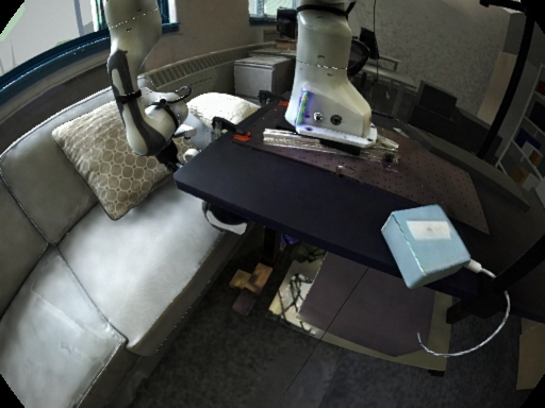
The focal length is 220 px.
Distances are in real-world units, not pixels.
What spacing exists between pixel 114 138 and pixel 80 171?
0.606ft

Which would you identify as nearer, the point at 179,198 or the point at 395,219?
the point at 395,219

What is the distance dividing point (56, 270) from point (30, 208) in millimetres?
283

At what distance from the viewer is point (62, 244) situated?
648 millimetres

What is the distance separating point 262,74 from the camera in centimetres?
161.3

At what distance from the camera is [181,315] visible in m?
0.63

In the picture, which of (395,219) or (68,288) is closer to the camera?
(395,219)

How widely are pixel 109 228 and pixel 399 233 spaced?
91.6 cm

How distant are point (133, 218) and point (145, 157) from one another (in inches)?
9.26

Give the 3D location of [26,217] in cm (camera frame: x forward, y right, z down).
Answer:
(50.4, -102.8, 5.6)

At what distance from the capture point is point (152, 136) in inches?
15.84

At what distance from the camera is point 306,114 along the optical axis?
16.83 inches

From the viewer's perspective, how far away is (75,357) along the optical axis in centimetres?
34.1

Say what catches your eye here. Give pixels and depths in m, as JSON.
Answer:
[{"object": "filing cabinet drawer", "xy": [245, 78], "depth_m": 1.697}]

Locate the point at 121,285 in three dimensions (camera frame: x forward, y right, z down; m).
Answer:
(0.538, -0.463, 0.250)

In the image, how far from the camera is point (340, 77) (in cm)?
37.4

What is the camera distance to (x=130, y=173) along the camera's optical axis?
0.69 m

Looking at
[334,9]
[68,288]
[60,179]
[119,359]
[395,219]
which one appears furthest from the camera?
[60,179]
